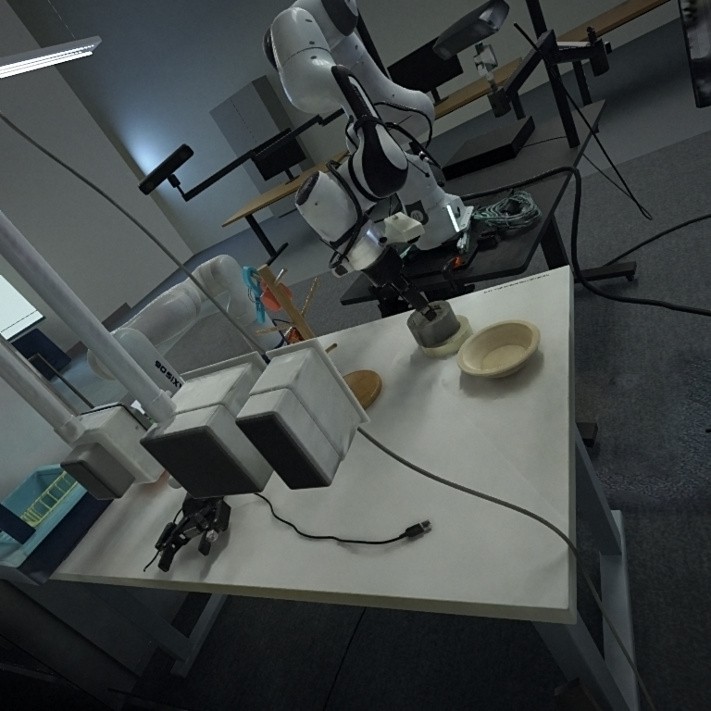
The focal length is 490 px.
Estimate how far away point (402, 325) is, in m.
1.24
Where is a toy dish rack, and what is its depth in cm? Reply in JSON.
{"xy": [31, 523], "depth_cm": 114.7}
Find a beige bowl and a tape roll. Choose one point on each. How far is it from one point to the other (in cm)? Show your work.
Beige bowl: pixel (495, 343), depth ≈ 96.2 cm
Tape roll: pixel (431, 351), depth ≈ 104.3 cm
Offset in the image plane ≈ 11.4 cm
Depth offset = 104.3 − 96.2 = 8.1 cm
Total distance = √(offset in the image plane² + depth offset²) = √(11.4² + 8.1²) = 14.0 cm
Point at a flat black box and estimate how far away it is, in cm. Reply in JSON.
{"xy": [465, 164], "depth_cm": 193.0}
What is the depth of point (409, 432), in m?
0.89
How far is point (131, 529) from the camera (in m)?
1.12
